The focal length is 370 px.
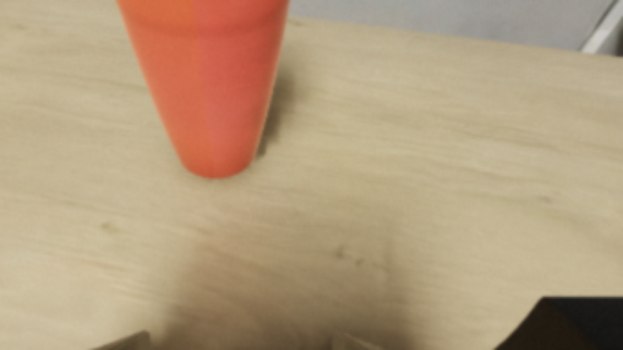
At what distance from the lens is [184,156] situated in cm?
20.3

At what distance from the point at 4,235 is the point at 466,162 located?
275mm

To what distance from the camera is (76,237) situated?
18.1 centimetres

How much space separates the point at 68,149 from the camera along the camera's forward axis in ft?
0.716

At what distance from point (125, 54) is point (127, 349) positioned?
0.259 m

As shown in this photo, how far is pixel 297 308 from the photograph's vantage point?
0.582 feet

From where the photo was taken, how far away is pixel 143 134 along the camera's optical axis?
0.773 ft

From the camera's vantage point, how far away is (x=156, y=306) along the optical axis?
0.545 ft

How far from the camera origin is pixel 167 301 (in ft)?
0.553

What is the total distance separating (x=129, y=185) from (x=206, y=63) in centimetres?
10.4

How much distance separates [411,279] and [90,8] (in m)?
0.373

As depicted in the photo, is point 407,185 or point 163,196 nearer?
point 163,196

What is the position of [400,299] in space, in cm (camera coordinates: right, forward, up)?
(4.1, 18.9, -5.9)

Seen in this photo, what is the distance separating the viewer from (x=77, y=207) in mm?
192

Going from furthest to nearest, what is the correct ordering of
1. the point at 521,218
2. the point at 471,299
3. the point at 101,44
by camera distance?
the point at 101,44 > the point at 521,218 > the point at 471,299

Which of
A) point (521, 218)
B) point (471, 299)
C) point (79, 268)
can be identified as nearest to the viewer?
point (79, 268)

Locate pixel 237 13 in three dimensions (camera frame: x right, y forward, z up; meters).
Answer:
(-0.028, 0.133, 0.059)

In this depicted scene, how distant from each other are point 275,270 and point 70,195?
0.126m

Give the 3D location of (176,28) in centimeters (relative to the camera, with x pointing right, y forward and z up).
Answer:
(-5.1, 13.1, 5.5)

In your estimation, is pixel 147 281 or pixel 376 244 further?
pixel 376 244

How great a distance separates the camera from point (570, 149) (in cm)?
28.1

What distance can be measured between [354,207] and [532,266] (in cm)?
9.3
